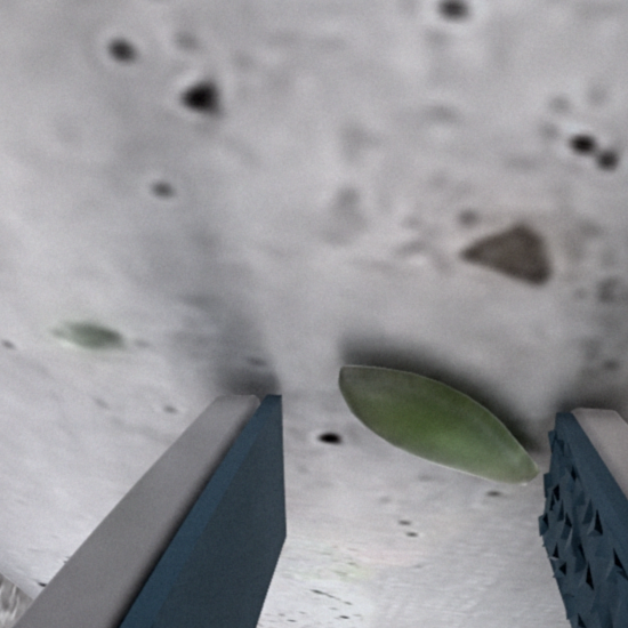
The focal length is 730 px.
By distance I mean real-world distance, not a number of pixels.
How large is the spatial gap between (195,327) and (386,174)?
0.106 ft

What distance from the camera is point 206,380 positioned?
0.094 meters

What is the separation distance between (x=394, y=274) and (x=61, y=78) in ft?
0.123

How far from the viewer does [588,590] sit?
65 millimetres

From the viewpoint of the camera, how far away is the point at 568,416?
0.086 m

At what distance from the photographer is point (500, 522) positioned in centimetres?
11.6

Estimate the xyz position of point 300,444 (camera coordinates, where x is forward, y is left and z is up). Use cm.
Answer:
(10.4, 0.2, -1.9)

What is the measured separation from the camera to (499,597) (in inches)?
5.77

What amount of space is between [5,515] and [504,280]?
0.121m

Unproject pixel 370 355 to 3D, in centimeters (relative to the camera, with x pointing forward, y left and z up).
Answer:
(8.6, -0.7, -0.5)

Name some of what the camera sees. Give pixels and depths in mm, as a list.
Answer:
- small leaf (466, 445): 87 mm

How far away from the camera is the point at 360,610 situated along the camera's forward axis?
0.164 m

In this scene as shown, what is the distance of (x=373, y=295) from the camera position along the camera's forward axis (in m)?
0.077

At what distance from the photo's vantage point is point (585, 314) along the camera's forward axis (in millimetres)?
74
